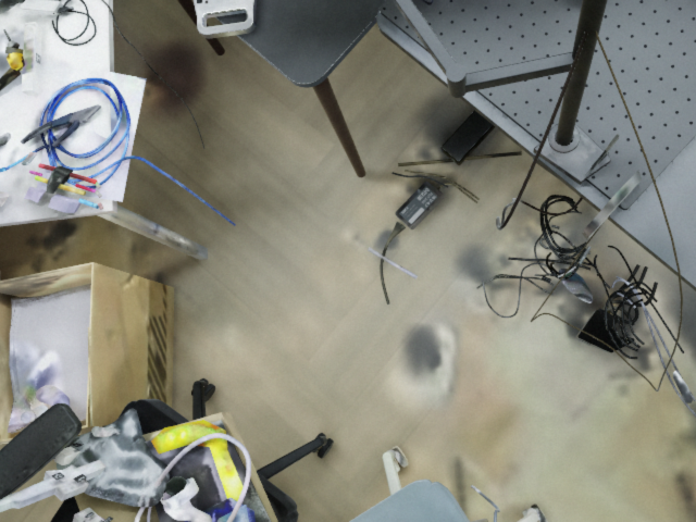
**If I'm looking through this camera, how far away is the pliers at [69, 119]? In cm, please. Format: JSON**
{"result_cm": 176}

**Is the surface at [406, 315] less than 300 cm from the camera? Format: JSON**
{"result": true}

**Along the viewing direction, how far away is the silver metal plate at [245, 5]? In cm, please. Format: JSON**
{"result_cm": 170}

**Along the viewing direction, how far away is the surface at [286, 74]? In cm, please. Format: JSON**
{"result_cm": 168}

**Is the surface at [149, 506] more than 100 cm from where the picture was taken? Format: JSON**
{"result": true}

